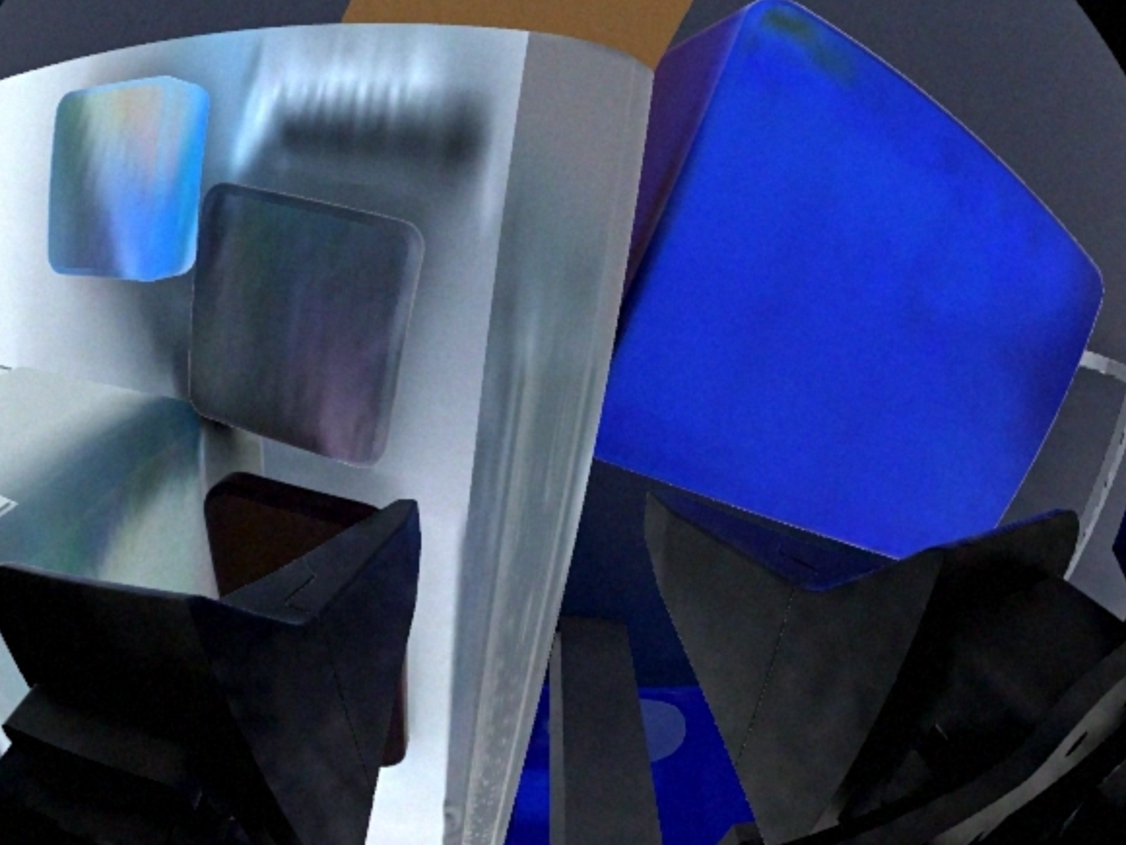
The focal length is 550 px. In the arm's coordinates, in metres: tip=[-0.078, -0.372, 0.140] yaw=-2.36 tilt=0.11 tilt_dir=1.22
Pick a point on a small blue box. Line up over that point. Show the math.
Small blue box: at (127, 230)
Going straight down, the gripper lands at: (537, 401)
Error right in the image ≈ -0.132 m
Error up in the image ≈ 0.065 m
Image right, in the arm's axes = (cos(yaw), sin(yaw)) = (cos(-2.36), sin(-2.36)) = (-0.710, -0.704)
Image up, in the arm's axes = (-sin(yaw), cos(yaw)) = (0.704, -0.710)
Move = error right × image right + error up × image up = -0.132 × (-0.710, -0.704) + 0.065 × (0.704, -0.710) = (0.139, 0.047) m
Target = tip + move = (-0.078, -0.372) + (0.139, 0.047) = (0.061, -0.325) m
Length of the move = √(0.139² + 0.047²) = 0.147 m
Already lined up (within 0.02 m)? 0.147 ≥ 0.02, so no
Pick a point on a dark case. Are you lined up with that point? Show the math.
Dark case: at (266, 274)
Going straight down, the gripper lands at: (537, 401)
Error right in the image ≈ -0.086 m
Error up in the image ≈ 0.046 m
Image right, in the arm's axes = (cos(yaw), sin(yaw)) = (cos(-2.36), sin(-2.36)) = (-0.710, -0.704)
Image up, in the arm's axes = (-sin(yaw), cos(yaw)) = (0.704, -0.710)
Move = error right × image right + error up × image up = -0.086 × (-0.710, -0.704) + 0.046 × (0.704, -0.710) = (0.093, 0.028) m
Target = tip + move = (-0.078, -0.372) + (0.093, 0.028) = (0.015, -0.344) m
Length of the move = √(0.093² + 0.028²) = 0.097 m
Lined up (within 0.02 m)? 0.097 ≥ 0.02, so no
